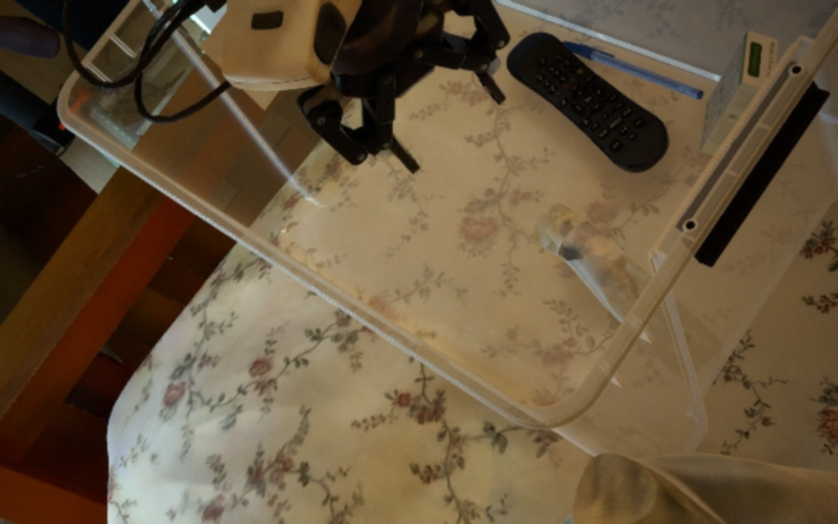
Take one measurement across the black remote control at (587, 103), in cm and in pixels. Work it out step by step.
Real span: about 4.7 cm
Opposite edges: (571, 122), (606, 81)
Span in pixels = sqrt((606 - 571)^2 + (122 - 81)^2) = 54 px
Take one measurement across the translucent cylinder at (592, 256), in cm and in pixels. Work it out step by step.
Real span: about 3.8 cm
Opposite edges: (577, 273), (609, 238)
Span in pixels = sqrt((609 - 577)^2 + (273 - 238)^2) = 47 px
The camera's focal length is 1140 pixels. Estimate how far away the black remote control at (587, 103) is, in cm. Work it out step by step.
Distance = focal length * real span / span in pixels = 1140 * 4.7 / 54 = 99.2 cm
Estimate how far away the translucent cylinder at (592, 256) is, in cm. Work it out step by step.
Distance = focal length * real span / span in pixels = 1140 * 3.8 / 47 = 92.2 cm
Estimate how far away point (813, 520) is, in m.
0.452
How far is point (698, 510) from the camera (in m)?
0.414
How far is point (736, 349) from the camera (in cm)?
87.4
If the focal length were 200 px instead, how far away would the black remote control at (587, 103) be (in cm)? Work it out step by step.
Distance = focal length * real span / span in pixels = 200 * 4.7 / 54 = 17.4 cm
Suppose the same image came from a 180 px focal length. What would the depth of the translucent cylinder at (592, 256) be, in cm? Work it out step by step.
Distance = focal length * real span / span in pixels = 180 * 3.8 / 47 = 14.6 cm
